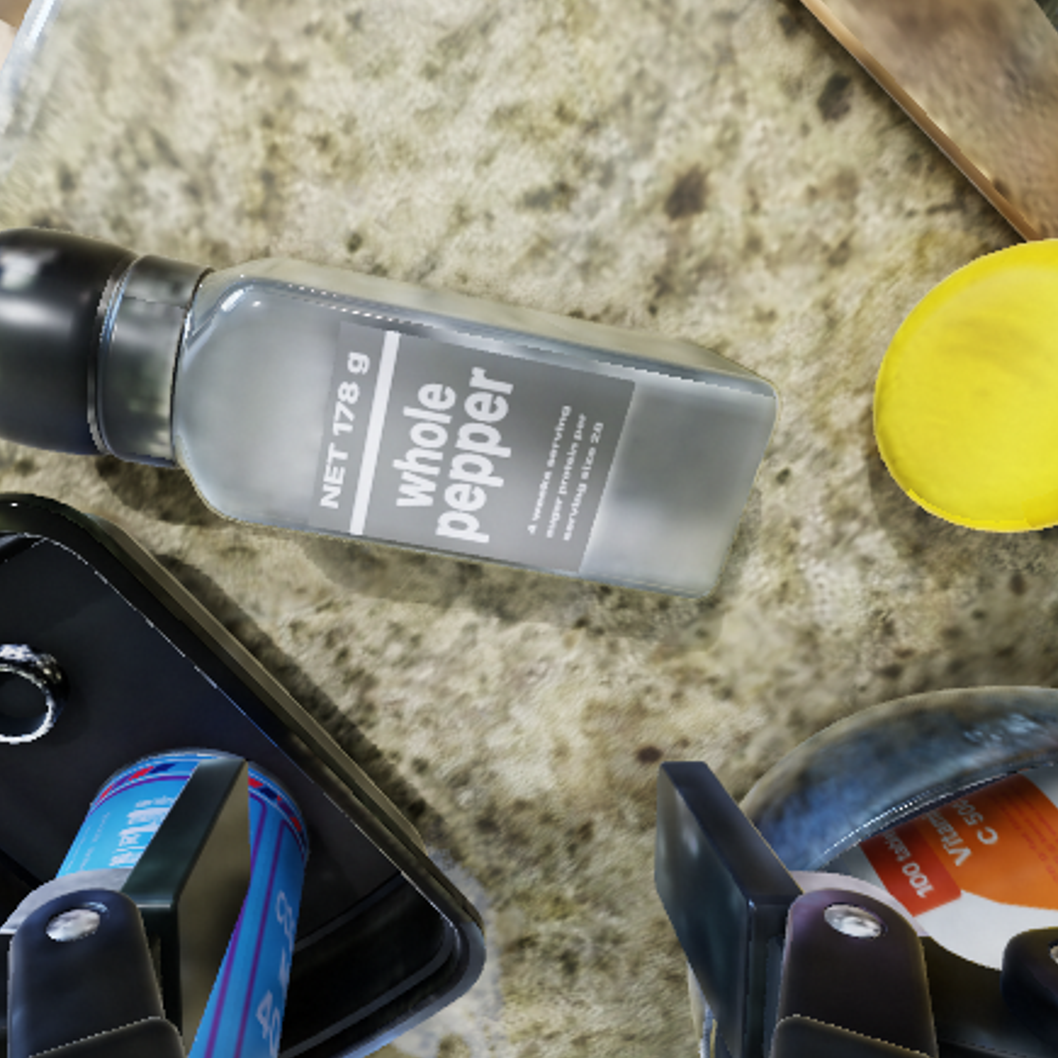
Let me know whether the spice bottle at x=400, y=385 exceeds 9.9 cm in width. (yes/no)
No
Range to the spice bottle at x=400, y=385?
16.5 cm
Whats the length of the spice bottle at x=400, y=385
12.6 cm
